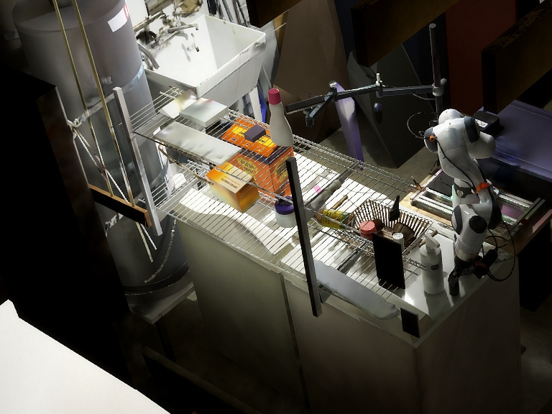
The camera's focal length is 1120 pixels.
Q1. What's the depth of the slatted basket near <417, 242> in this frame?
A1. 4.58 meters.

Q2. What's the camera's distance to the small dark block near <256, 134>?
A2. 4.14 meters.

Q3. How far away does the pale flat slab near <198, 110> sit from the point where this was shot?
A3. 4.30 meters.

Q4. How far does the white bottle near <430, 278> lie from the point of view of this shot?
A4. 4.32 meters.

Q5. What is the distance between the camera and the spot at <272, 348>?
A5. 5.08 meters.

